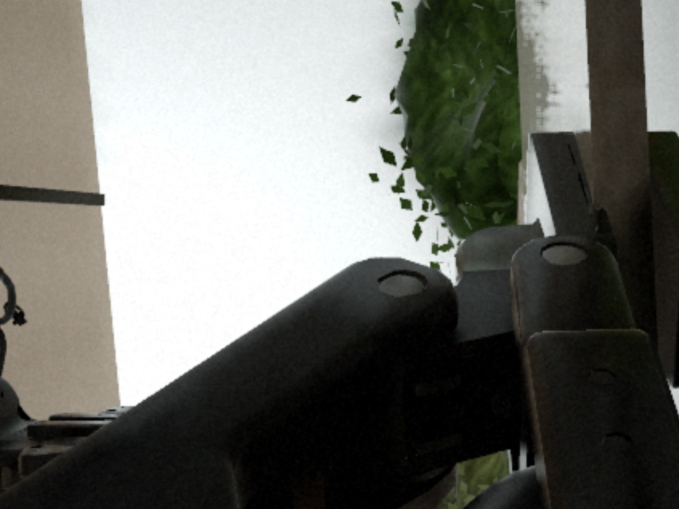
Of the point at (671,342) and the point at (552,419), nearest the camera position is the point at (552,419).
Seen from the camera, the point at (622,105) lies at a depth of 142 mm.
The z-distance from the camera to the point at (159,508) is 89 mm.
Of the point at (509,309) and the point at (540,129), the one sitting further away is the point at (540,129).
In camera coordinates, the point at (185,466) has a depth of 94 mm.
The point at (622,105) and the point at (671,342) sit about 31 mm from each other.
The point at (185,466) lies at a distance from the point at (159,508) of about 5 mm.
